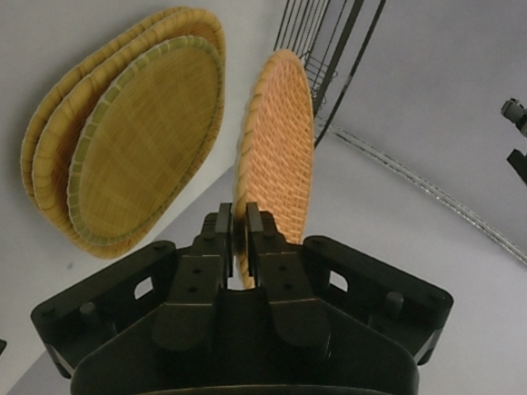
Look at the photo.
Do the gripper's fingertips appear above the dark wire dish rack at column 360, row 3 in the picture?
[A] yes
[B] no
[B] no
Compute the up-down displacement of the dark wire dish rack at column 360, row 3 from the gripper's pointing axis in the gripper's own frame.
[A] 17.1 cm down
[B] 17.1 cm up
[B] 17.1 cm up
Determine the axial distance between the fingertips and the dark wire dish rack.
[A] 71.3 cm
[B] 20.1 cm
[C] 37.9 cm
[B] 20.1 cm
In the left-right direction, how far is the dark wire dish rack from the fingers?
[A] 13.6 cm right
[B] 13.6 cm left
[A] 13.6 cm right
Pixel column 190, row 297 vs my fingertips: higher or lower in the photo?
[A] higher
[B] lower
[B] lower
